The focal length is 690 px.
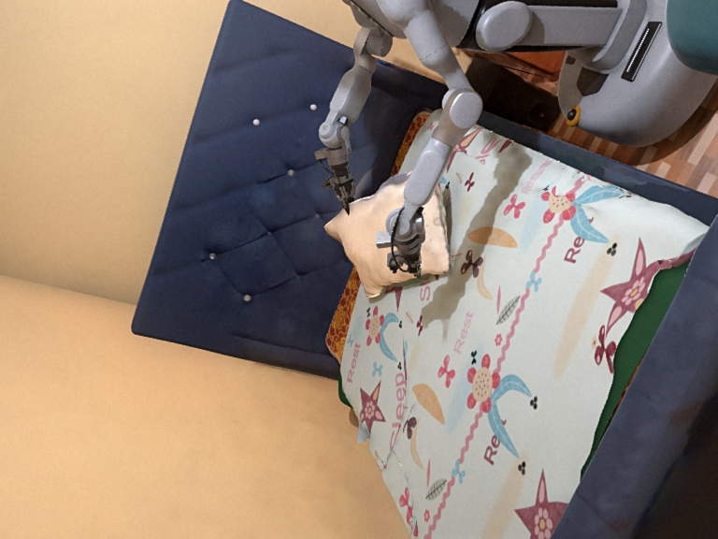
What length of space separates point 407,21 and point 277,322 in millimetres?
1684

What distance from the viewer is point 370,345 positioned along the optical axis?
2611mm

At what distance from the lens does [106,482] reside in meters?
2.19

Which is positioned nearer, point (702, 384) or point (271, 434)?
point (702, 384)

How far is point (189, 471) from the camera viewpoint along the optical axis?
238.4cm

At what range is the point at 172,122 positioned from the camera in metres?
2.89

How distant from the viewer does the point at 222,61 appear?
2637 mm

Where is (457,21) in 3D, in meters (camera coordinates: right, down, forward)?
(0.277, -0.698, 1.939)

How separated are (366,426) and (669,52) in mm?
1537

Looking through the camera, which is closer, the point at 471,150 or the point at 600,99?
the point at 600,99

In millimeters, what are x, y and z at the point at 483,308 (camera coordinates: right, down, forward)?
(359, 112, 1982)

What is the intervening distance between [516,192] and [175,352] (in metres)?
1.70

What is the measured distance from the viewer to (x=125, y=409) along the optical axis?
8.317 ft

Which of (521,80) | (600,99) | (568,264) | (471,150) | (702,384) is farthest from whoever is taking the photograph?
(521,80)

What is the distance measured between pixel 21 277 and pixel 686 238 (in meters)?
2.69

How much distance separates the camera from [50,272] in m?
3.04

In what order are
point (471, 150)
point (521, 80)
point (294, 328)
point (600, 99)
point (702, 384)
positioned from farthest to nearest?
point (294, 328) → point (521, 80) → point (471, 150) → point (600, 99) → point (702, 384)

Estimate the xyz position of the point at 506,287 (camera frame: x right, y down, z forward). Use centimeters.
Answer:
(40.7, 5.0, 190.7)

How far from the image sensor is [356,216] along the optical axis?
248.3 centimetres

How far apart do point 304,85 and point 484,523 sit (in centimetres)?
179.2

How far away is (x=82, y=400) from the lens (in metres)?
2.49

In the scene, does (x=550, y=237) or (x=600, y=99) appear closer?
(x=550, y=237)

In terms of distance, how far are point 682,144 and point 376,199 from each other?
98.9cm
